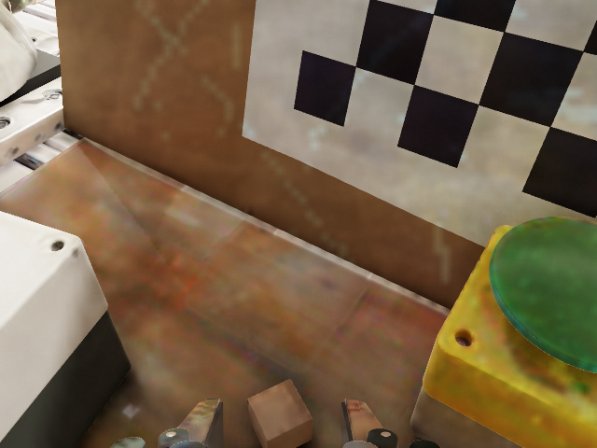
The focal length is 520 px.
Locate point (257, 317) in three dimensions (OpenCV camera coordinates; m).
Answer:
(-0.020, 0.047, 0.259)

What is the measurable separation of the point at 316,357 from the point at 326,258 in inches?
2.45

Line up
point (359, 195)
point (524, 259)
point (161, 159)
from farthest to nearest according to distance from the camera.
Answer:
1. point (161, 159)
2. point (359, 195)
3. point (524, 259)

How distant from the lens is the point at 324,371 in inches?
9.36

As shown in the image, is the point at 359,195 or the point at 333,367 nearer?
the point at 333,367

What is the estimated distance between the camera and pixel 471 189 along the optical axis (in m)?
0.23

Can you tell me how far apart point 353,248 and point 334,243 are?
11mm

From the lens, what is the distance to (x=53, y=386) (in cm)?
18.8

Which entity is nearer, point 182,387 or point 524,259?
point 524,259

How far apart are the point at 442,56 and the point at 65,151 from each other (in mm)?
261

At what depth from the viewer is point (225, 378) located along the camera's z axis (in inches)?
9.26

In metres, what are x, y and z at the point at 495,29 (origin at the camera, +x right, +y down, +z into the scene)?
(0.077, -0.076, 0.202)

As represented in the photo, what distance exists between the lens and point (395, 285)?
274 millimetres

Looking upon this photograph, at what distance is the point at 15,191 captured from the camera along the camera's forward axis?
1.069 feet

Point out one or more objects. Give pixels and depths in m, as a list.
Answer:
- small wooden cube [272,413]: 0.203 m

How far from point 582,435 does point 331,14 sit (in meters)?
0.19

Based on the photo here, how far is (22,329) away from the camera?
16.4 centimetres

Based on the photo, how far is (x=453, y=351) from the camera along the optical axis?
16.9cm
